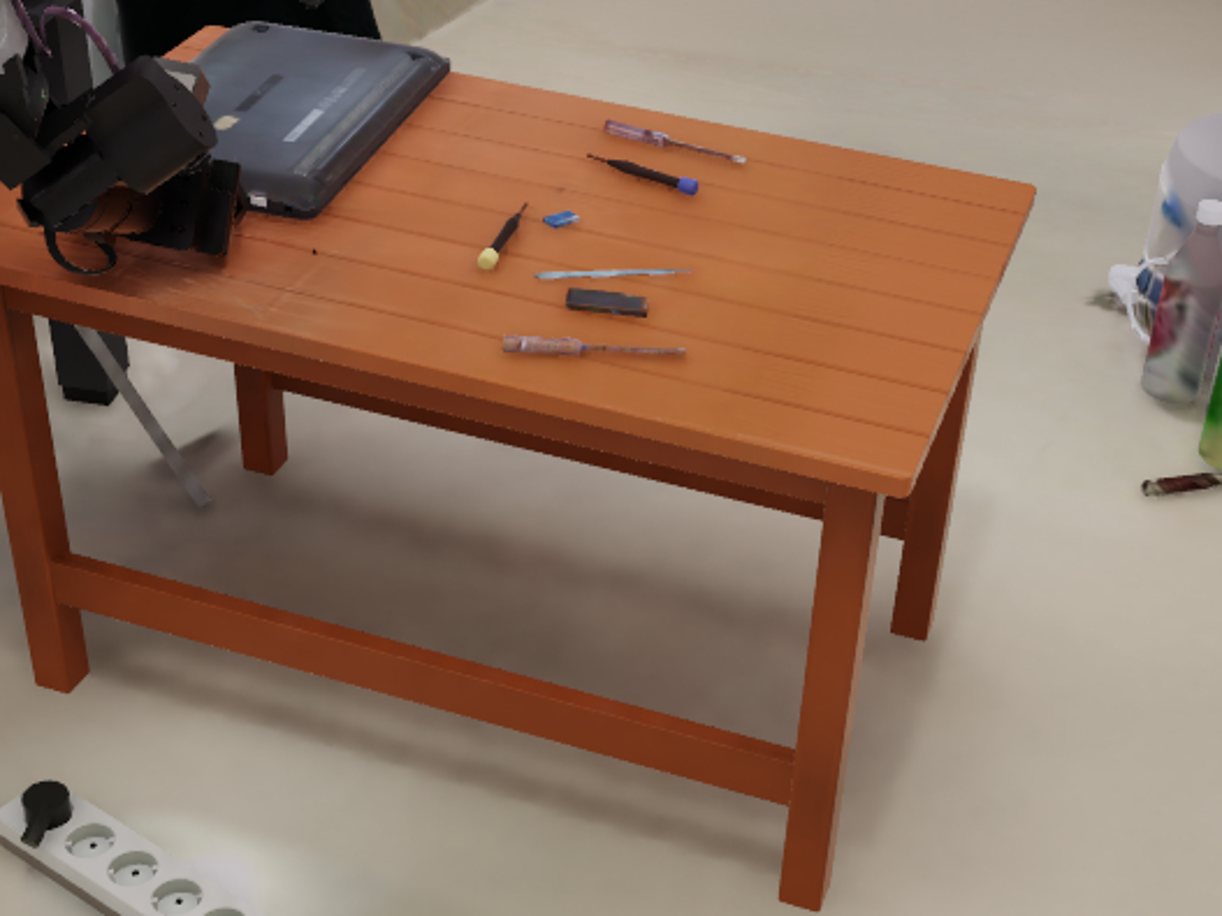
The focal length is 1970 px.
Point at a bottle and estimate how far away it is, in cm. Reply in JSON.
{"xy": [1179, 379], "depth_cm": 217.7}
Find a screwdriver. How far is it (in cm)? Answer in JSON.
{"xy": [520, 346], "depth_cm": 135.8}
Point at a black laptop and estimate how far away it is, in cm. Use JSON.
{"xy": [418, 98], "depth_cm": 167.1}
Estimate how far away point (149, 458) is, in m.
2.01
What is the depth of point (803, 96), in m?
2.83
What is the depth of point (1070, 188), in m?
2.63
